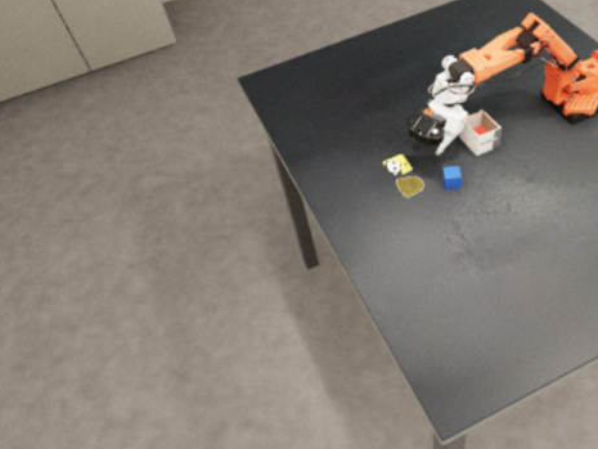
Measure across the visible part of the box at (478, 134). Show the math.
Physical size ≈ 6.9 cm
Edge pixels: (467, 146), (493, 120)
Size in pixels = sqrt((493 - 467)^2 + (146 - 120)^2) = 37 px
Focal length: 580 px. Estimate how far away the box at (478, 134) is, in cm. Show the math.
Distance = focal length * physical size / size in pixels = 580 * 6.9 / 37 = 108.2 cm
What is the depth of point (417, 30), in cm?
137.5
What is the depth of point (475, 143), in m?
1.090
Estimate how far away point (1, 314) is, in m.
1.854
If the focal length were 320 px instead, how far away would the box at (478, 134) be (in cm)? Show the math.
Distance = focal length * physical size / size in pixels = 320 * 6.9 / 37 = 59.7 cm
